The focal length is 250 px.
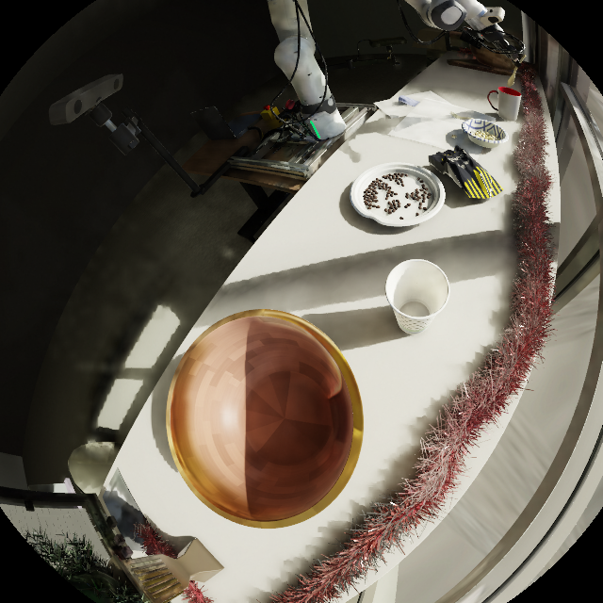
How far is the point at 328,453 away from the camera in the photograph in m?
0.34

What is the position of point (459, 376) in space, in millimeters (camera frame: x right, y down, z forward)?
(251, 119, 333)

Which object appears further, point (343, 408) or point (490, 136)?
point (490, 136)

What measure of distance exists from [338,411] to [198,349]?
0.24 m

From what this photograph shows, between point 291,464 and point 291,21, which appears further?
point 291,21

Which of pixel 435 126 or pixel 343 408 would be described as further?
pixel 435 126

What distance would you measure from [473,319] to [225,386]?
0.45 meters

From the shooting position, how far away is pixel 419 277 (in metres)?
0.35

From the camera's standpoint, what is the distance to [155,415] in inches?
20.19

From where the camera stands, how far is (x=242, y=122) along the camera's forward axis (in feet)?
3.87

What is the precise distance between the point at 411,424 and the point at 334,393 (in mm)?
135

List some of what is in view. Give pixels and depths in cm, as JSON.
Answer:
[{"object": "white patterned paper cup", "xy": [418, 282], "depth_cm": 35.6}, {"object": "white small plate", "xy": [415, 170], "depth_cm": 51.2}, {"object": "open laptop computer", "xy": [213, 131], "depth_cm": 115.3}]

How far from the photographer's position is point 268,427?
1.312 ft

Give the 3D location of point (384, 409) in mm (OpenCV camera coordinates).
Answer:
(132, 171, 359)

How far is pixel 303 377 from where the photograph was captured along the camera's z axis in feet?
1.36

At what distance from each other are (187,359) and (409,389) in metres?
0.35

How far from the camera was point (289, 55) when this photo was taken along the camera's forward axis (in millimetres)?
443

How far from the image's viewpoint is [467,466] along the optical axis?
0.27 m
